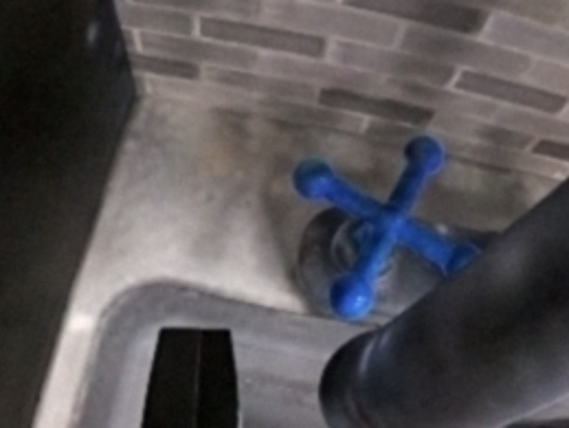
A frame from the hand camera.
**Question:** Where along the depth axis is the blue cross tap handle seen at 383,220, counting from the camera? Measure in cm. Leave out the unit.
**Answer:** 15.2

**Question:** how far away is the spot at pixel 411,242 from the camera in this shot
Measure in cm. Leave out the unit.
**Answer:** 15.3

**Question:** The spot at pixel 269,328 or the spot at pixel 462,317: which one is farther away from the camera?
**Answer:** spot at pixel 269,328

**Question:** How far does the spot at pixel 383,376 lie from the point of view of this shot? Measure in cm. Leave out the unit.
**Answer:** 6.4

**Question:** How far into the scene is the spot at pixel 403,176, counting from the camera? Measure in cm. Leave out the unit.
**Answer:** 15.9

**Question:** Which object, the spot at pixel 207,400 or the spot at pixel 405,205, has more distance to the camera?
**Answer:** spot at pixel 405,205

